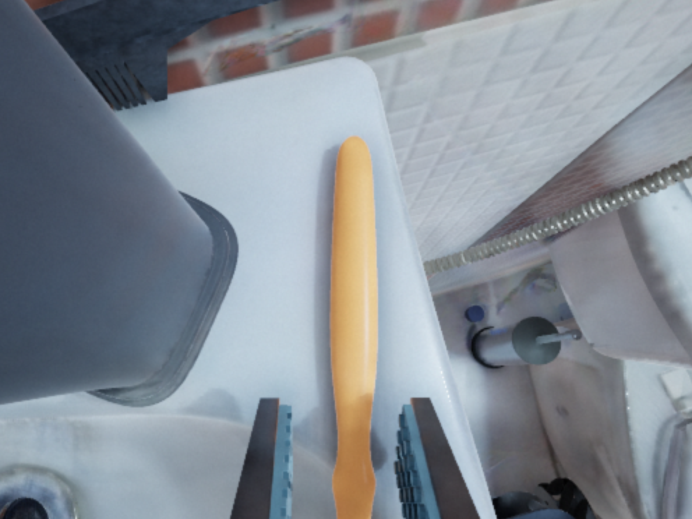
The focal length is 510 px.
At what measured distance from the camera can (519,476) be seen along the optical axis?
120.3cm

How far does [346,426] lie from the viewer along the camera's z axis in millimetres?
139

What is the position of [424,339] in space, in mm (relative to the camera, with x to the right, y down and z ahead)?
(23, 24, 153)

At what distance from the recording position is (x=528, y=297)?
1297mm

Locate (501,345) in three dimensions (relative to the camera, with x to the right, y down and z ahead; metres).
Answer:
(0.318, 0.176, 1.078)

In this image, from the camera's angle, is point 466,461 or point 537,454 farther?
point 537,454

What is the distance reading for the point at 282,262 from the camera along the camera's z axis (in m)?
0.153

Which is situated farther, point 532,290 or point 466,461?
point 532,290

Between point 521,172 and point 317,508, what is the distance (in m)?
0.293

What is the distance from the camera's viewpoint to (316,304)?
0.151 meters

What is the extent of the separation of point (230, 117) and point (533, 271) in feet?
4.138

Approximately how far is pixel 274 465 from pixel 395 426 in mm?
51

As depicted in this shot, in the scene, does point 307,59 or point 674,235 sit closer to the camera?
point 307,59

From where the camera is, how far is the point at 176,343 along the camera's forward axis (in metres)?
0.137

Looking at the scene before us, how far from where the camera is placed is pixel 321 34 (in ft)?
0.516

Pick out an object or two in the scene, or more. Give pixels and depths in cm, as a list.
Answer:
- grey cylinder (507, 338): 104.8 cm
- flexible ribbed hose (638, 187): 38.1 cm

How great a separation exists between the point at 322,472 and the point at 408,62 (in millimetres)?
142

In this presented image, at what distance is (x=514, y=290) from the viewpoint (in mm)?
1298
